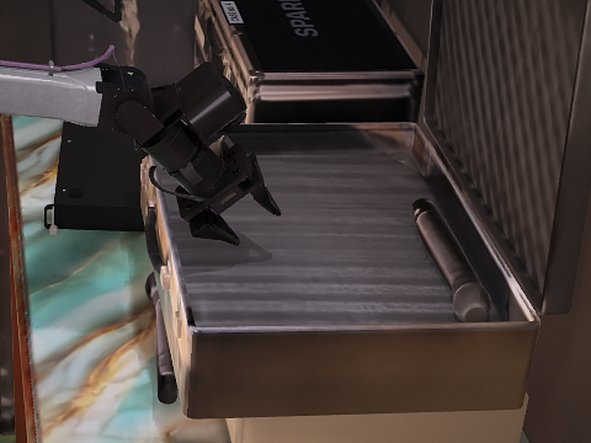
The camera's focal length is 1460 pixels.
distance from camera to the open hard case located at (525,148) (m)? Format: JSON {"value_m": 1.79}
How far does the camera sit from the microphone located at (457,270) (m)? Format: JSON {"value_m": 1.85}
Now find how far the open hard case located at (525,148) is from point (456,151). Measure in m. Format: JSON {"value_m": 0.28}
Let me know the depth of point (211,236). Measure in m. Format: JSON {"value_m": 1.79}
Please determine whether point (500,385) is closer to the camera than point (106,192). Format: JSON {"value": true}
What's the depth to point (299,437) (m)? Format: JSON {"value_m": 1.78}
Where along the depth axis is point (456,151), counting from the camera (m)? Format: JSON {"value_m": 2.07}
